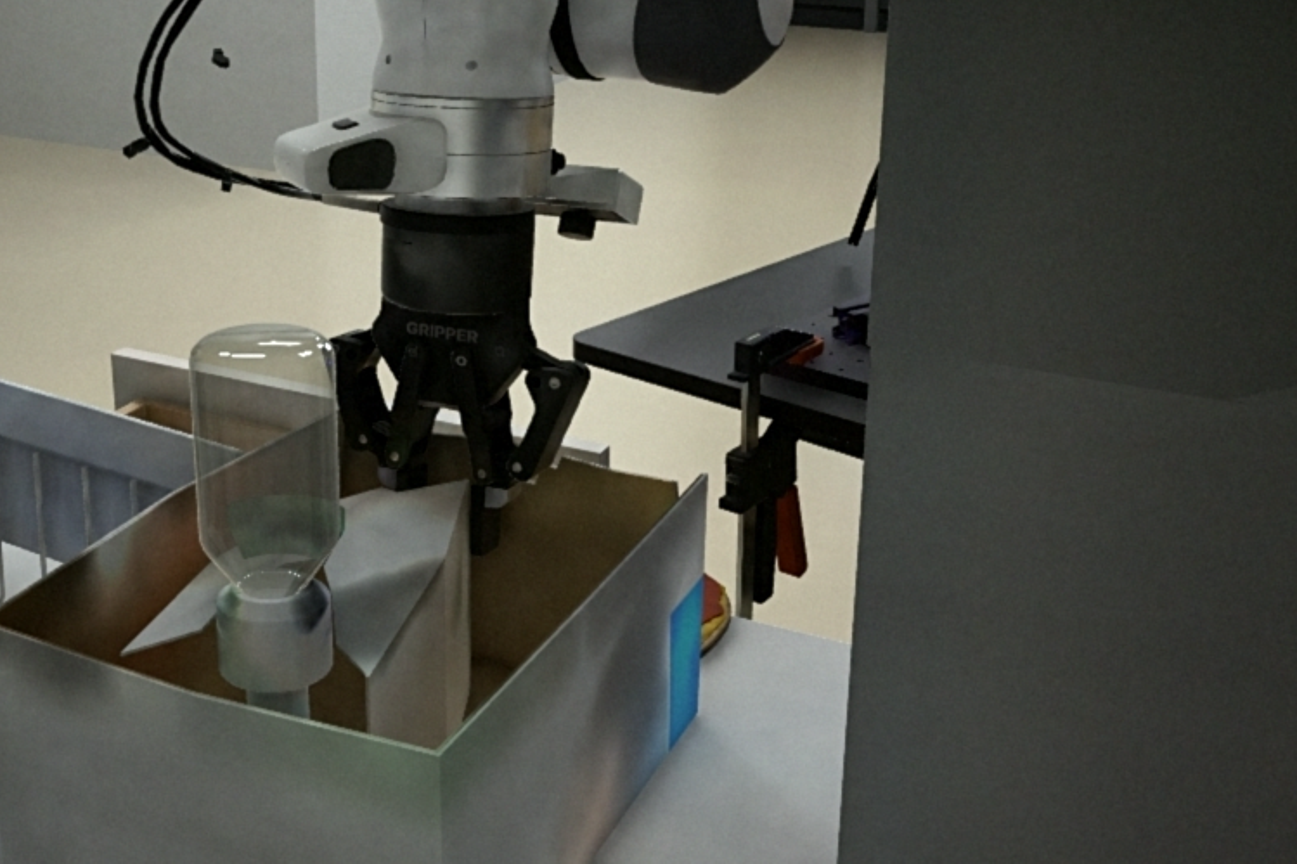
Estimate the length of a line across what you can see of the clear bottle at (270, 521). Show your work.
Real size: about 6.0 cm
Endpoints: (199, 526), (344, 517)
Size in the image = sqrt((344 - 199)^2 + (526 - 517)^2) = 145 px
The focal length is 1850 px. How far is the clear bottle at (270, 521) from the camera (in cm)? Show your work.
Distance from the camera = focal length * real size / size in the image = 1850 * 6.0 / 145 = 76.6 cm
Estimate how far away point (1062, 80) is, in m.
0.384
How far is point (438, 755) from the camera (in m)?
0.647
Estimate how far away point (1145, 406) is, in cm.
39.4
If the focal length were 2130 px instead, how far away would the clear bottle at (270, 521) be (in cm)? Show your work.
Distance from the camera = focal length * real size / size in the image = 2130 * 6.0 / 145 = 88.1 cm
